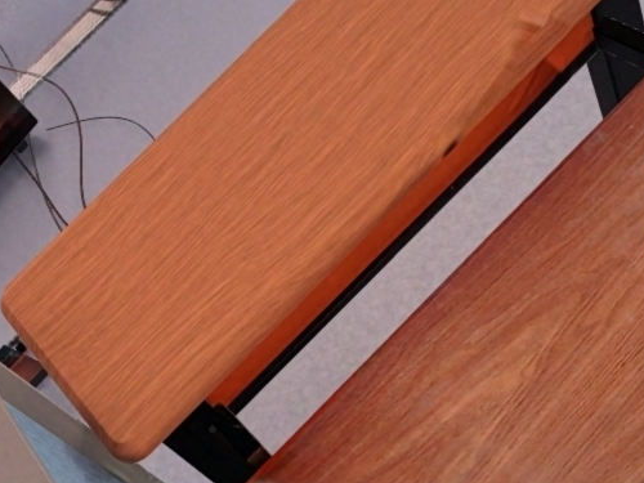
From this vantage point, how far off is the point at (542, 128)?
It's roughly 170.2cm from the lens.
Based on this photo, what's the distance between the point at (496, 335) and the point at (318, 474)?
It comes to 16.9cm.
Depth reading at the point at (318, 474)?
It's roughly 80.3cm from the lens.
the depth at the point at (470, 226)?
The depth is 165.4cm.
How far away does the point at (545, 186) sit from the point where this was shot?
It's 86.6cm away.
